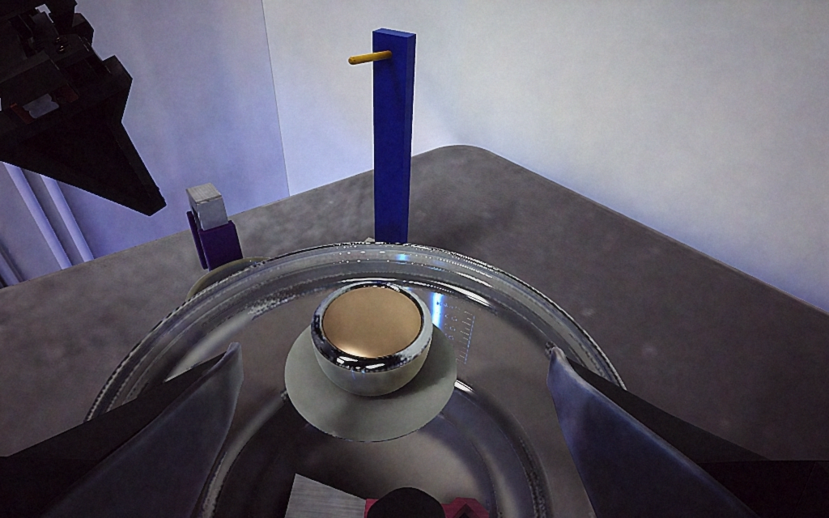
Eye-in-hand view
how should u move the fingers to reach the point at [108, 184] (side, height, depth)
141 millimeters left, 34 millimeters up, 118 millimeters forward
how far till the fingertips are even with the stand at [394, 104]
275 millimeters
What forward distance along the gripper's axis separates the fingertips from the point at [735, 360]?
235 millimeters
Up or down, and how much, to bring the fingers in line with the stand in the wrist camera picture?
69 millimeters up
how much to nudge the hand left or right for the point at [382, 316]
5 millimeters left
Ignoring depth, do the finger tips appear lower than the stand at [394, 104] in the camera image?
yes
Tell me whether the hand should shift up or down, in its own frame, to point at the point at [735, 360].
down
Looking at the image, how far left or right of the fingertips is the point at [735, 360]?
304 millimeters right
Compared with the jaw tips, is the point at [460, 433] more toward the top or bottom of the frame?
bottom
